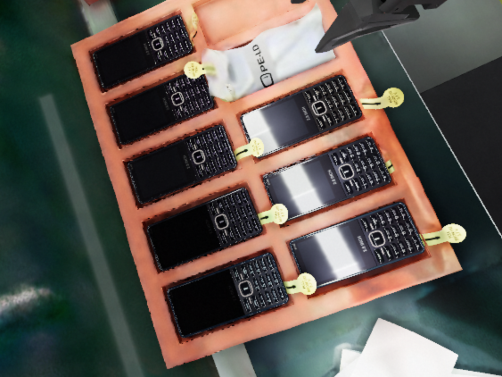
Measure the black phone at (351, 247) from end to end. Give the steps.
Physical span ≈ 12.6 cm
Edges: (297, 267), (414, 225)
Apparent span = sqrt((414 - 297)^2 + (267 - 225)^2) = 124 px
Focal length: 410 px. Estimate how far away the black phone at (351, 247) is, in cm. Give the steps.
Depth = focal length * physical span / apparent span = 410 * 12.6 / 124 = 41.7 cm
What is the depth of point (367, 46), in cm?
49.1
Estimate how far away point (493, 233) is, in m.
0.429
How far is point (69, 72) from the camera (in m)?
0.575
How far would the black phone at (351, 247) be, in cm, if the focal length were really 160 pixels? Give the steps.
Depth = focal length * physical span / apparent span = 160 * 12.6 / 124 = 16.3 cm
